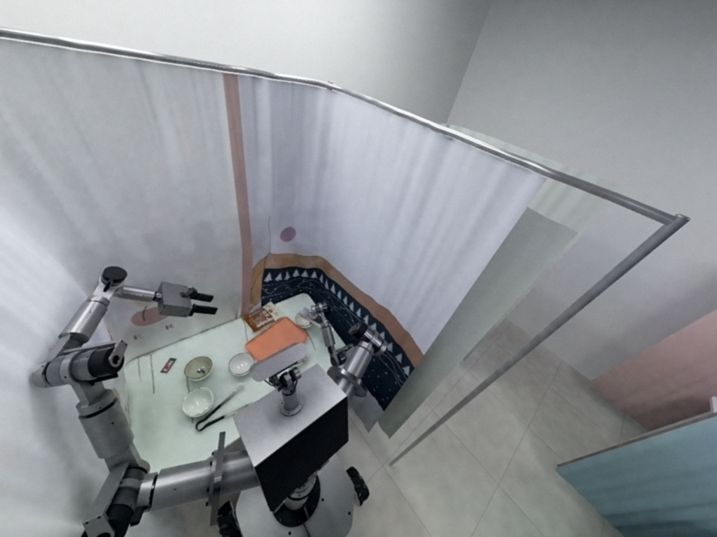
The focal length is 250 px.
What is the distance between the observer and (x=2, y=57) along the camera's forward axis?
1.769 ft

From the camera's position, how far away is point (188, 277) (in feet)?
3.692

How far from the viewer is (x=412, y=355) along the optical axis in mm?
1132

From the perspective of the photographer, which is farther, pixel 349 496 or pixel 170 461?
pixel 349 496

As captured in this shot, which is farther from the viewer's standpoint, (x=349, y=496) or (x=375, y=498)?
(x=375, y=498)

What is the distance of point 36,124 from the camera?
61.8cm

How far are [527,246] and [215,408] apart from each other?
1.388m

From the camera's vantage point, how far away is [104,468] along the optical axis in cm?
70.9

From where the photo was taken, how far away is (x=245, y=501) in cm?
122.3

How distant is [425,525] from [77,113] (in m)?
2.459

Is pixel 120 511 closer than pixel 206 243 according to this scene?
Yes

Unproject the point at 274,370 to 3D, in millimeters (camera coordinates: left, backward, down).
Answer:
(221, -653, 269)

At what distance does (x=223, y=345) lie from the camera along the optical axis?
1359 mm

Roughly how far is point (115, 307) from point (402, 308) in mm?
1176

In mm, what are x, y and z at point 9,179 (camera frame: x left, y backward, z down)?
(893, -633, -228)

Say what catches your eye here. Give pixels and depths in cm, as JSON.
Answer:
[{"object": "white bowl", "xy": [204, 396], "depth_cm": 114.4}, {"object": "beige grey bowl", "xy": [199, 365], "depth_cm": 124.2}]

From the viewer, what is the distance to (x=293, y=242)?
4.591ft

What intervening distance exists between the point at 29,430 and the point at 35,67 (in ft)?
2.614
